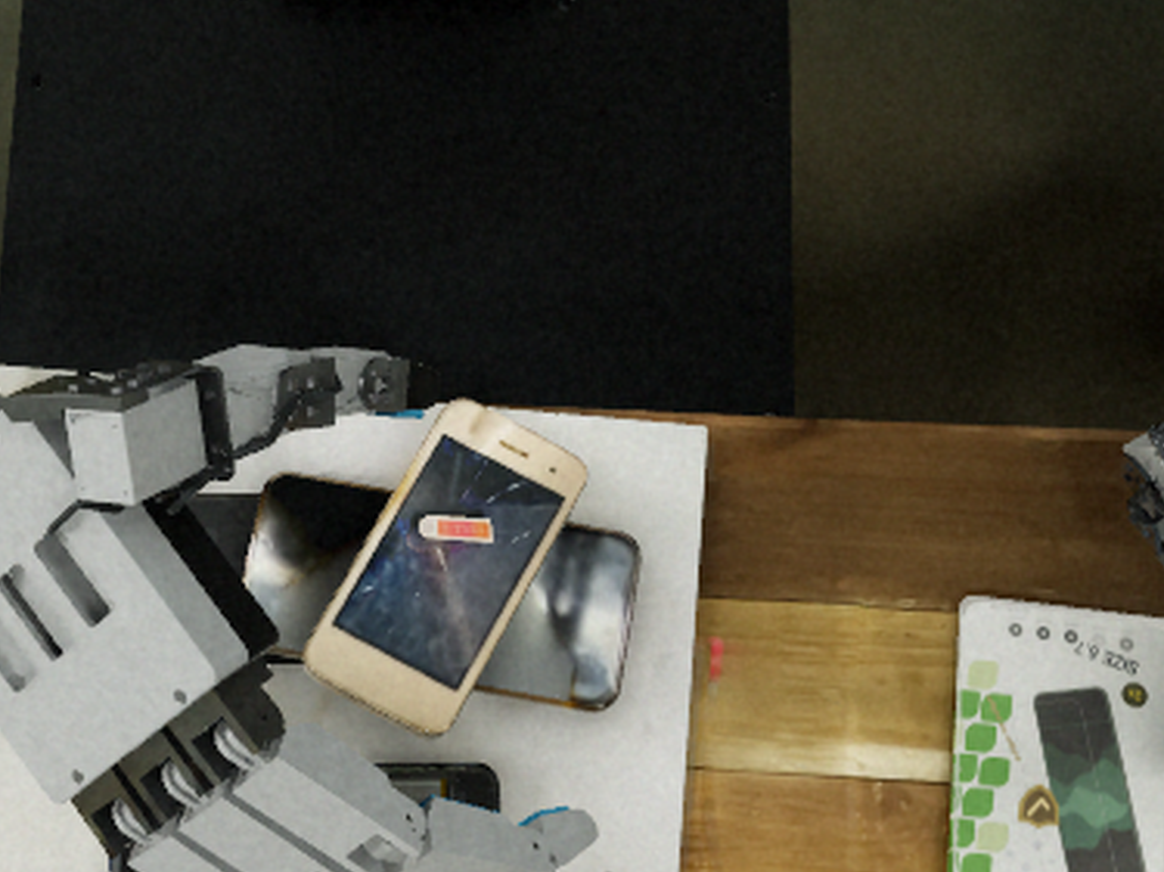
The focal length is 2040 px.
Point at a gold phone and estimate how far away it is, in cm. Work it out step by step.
Position in the image: (398, 603)
Edge pixels: (365, 710), (523, 425)
Apparent size = √((523 − 365)² + (710 − 425)²) = 326 px
True size ≈ 13.7 cm
Depth = focal length × true size / apparent size = 2040 × 13.7 / 326 = 85.7 cm
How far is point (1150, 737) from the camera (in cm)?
84.6
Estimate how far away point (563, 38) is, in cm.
136.2
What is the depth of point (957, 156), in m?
1.727
